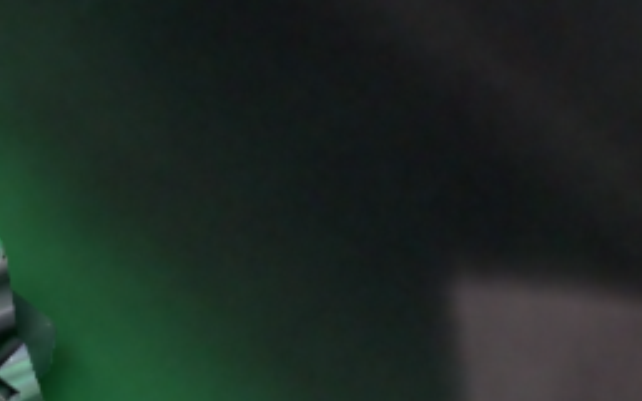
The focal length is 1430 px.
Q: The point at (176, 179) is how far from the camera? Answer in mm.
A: 322mm
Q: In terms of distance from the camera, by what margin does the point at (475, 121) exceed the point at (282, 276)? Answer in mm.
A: 48mm
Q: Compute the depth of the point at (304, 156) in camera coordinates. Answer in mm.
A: 336mm
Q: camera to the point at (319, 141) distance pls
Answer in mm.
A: 341mm
